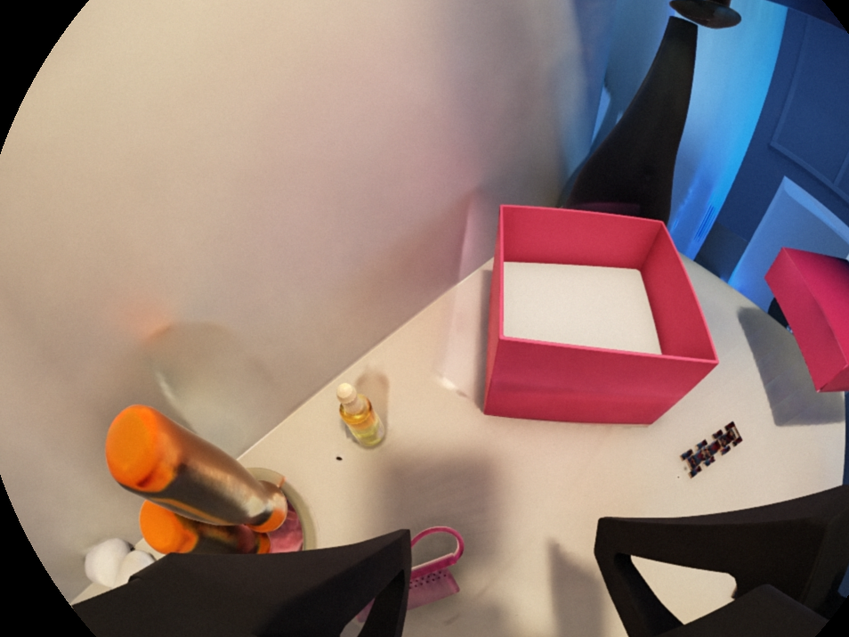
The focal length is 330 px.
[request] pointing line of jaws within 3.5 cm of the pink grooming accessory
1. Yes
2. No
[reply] 2. No
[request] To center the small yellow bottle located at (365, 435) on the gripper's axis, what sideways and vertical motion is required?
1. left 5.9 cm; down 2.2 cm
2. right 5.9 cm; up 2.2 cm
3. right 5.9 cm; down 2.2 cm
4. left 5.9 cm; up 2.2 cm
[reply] 4. left 5.9 cm; up 2.2 cm
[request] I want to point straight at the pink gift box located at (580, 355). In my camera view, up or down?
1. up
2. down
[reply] 1. up
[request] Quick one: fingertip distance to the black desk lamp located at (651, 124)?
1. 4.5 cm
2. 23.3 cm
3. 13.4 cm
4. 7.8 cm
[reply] 2. 23.3 cm
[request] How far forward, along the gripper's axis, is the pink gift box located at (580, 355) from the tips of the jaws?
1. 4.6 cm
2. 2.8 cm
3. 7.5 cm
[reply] 2. 2.8 cm
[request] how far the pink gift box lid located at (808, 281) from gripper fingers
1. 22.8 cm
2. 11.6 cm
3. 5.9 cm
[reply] 1. 22.8 cm
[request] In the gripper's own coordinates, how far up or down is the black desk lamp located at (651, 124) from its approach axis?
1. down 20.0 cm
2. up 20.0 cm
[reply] 2. up 20.0 cm
